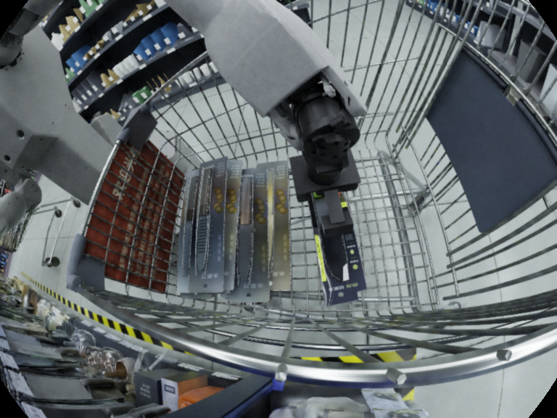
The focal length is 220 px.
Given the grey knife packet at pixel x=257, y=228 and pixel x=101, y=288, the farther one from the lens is the grey knife packet at pixel x=257, y=228.
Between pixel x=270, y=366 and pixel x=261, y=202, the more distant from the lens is pixel x=261, y=202.
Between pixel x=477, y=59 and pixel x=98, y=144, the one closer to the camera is pixel x=477, y=59.
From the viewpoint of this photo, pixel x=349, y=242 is 0.40 metres away.
